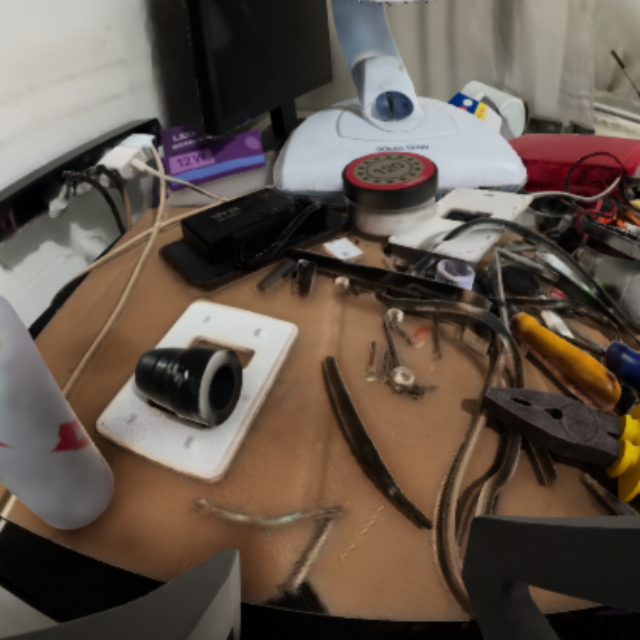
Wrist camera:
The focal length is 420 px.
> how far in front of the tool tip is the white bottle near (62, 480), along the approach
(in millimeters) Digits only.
82
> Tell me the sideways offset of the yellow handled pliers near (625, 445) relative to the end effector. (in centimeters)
16.3 right
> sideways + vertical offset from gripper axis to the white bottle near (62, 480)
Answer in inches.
3.9 left, then 0.9 down
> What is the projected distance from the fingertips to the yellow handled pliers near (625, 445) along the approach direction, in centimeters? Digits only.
8.3
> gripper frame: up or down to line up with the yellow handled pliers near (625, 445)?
down
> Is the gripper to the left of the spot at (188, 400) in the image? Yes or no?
no
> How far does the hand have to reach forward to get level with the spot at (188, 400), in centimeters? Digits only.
12.4
